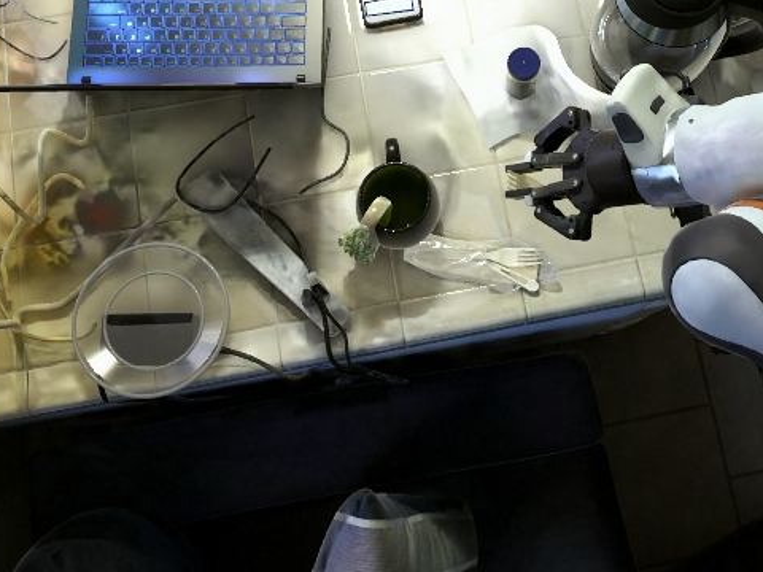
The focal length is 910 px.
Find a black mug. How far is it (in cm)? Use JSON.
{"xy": [410, 189], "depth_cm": 116.4}
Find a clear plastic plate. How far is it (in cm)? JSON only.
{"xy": [161, 347], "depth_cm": 109.0}
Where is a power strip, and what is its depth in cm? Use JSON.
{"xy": [251, 247], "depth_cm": 112.8}
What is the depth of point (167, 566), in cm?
131.7
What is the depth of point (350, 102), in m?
1.200
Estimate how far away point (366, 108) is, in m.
1.199
